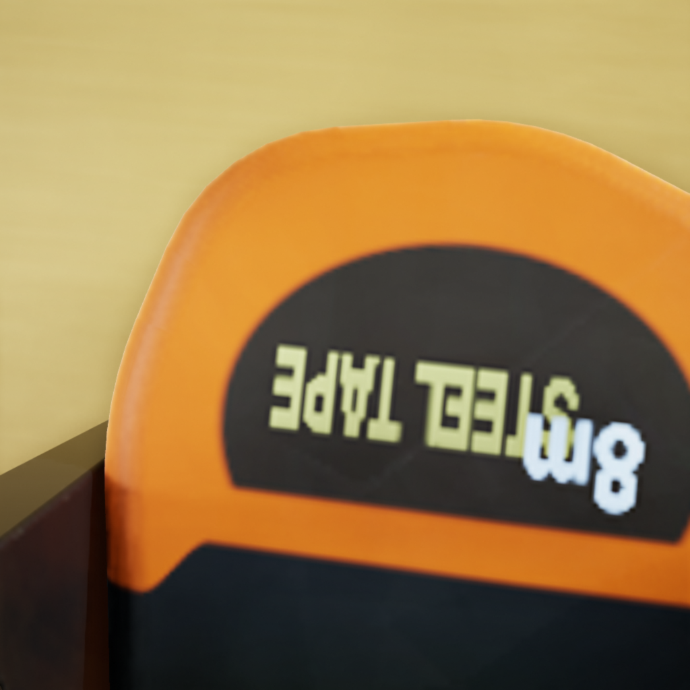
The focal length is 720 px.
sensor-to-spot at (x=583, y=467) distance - 74 millimetres
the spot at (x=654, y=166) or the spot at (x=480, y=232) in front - The spot at (x=480, y=232)
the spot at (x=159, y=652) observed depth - 75 millimetres
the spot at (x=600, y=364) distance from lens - 75 millimetres
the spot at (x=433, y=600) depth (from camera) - 74 millimetres
